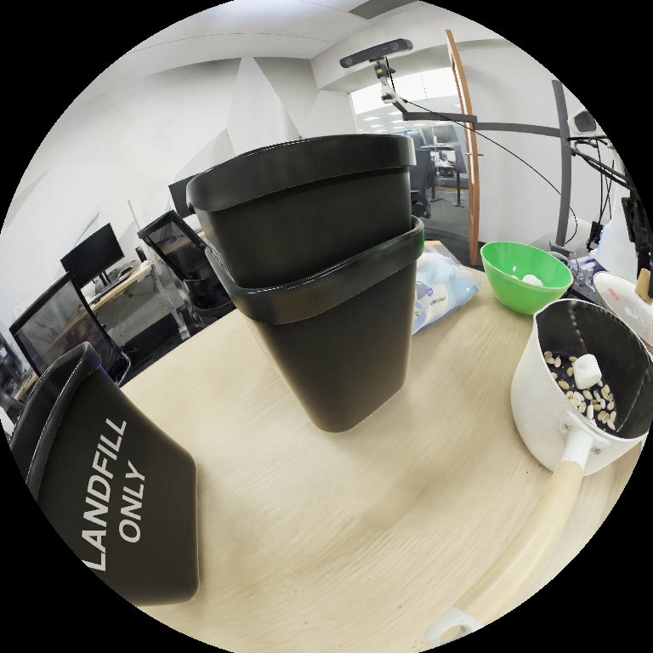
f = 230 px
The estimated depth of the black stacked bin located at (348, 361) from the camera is 133 mm.
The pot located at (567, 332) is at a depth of 168 mm.
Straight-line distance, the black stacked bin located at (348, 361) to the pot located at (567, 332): 270 mm.
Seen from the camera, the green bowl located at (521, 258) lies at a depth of 296 mm.
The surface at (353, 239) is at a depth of 99 mm.
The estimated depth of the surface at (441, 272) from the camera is 271 mm.
